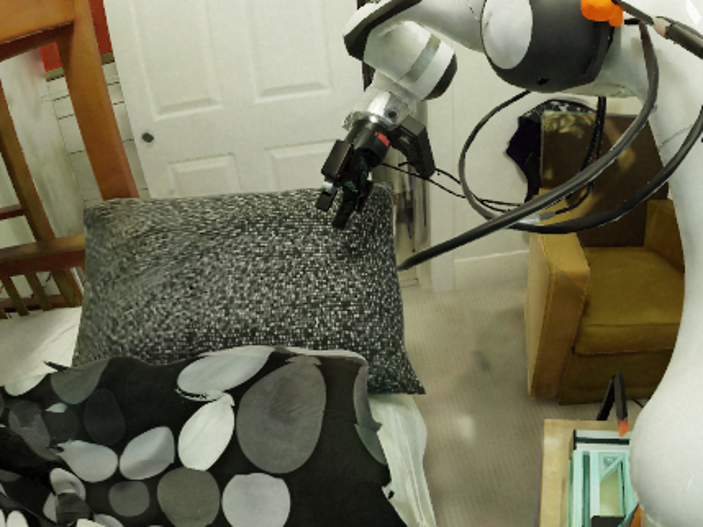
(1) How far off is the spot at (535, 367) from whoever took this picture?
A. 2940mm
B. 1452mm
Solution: B
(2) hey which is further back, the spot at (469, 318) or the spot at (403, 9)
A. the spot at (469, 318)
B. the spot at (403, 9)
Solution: A
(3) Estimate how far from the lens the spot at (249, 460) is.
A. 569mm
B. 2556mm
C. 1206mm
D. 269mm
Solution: A
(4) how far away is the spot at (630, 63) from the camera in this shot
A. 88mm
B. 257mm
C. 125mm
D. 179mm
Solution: B
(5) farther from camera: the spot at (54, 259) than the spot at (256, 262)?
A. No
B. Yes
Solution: B
